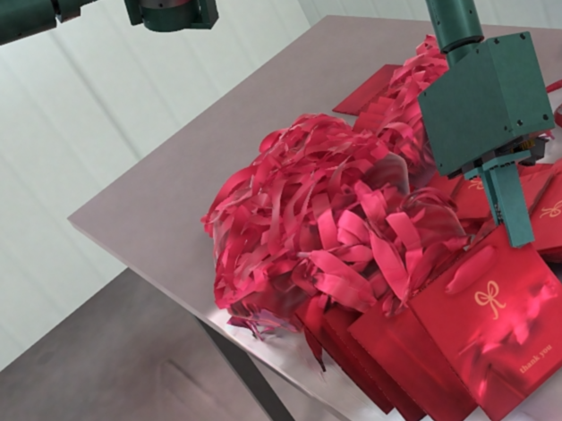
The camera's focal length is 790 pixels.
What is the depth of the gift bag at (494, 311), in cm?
74.8
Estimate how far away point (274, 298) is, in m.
0.885
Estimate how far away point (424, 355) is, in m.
0.762
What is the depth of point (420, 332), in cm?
76.7
